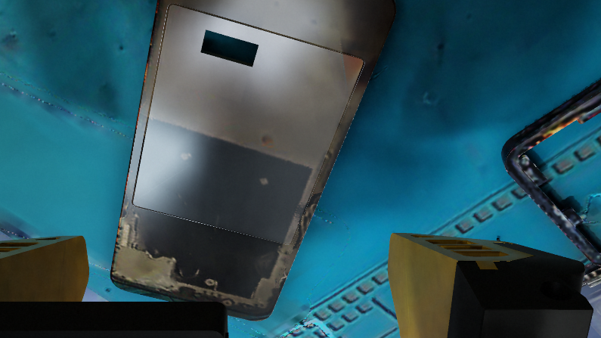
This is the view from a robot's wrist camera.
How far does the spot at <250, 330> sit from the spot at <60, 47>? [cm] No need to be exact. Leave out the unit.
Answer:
15
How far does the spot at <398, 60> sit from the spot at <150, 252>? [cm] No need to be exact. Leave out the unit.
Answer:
12
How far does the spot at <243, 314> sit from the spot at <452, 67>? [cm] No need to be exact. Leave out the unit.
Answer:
14
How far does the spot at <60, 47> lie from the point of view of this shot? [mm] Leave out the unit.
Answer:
212
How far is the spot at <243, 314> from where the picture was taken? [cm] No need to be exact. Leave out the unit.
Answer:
28
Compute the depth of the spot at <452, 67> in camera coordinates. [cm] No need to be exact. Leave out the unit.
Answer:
21
